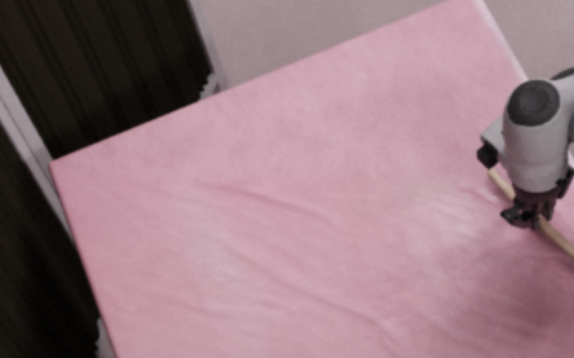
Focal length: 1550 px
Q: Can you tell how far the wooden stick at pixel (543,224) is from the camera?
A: 2.33 metres
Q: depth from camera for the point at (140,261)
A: 2.44 metres
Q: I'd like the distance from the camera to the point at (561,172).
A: 2.16 metres
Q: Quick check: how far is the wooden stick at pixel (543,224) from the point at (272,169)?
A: 0.44 metres
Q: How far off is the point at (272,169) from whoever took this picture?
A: 2.48 metres
